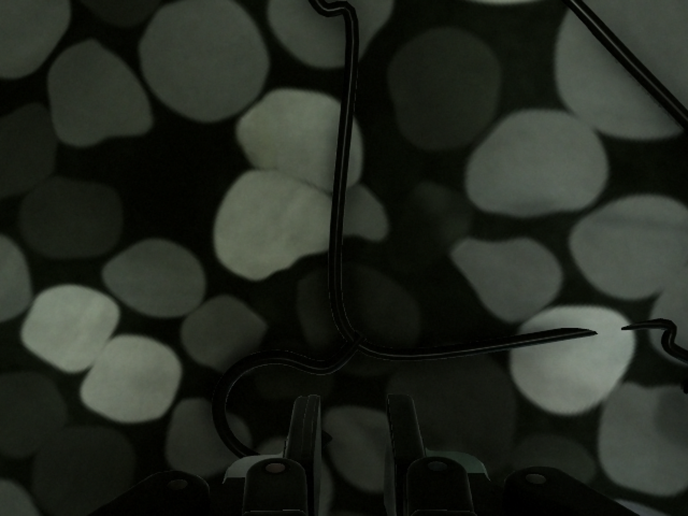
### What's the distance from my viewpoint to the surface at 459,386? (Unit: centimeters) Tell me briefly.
From where the picture was taken, the surface at 459,386 is about 34.3 centimeters away.

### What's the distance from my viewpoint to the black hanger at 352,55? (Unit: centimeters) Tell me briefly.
From where the picture was taken, the black hanger at 352,55 is about 30.6 centimeters away.

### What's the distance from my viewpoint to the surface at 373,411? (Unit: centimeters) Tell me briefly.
From where the picture was taken, the surface at 373,411 is about 35.4 centimeters away.

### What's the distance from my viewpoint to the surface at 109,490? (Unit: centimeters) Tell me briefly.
From where the picture was taken, the surface at 109,490 is about 33.6 centimeters away.

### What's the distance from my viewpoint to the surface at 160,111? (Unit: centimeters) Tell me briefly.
From where the picture was taken, the surface at 160,111 is about 33.1 centimeters away.

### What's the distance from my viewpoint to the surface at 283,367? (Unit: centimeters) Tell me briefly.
From where the picture was taken, the surface at 283,367 is about 35.0 centimeters away.

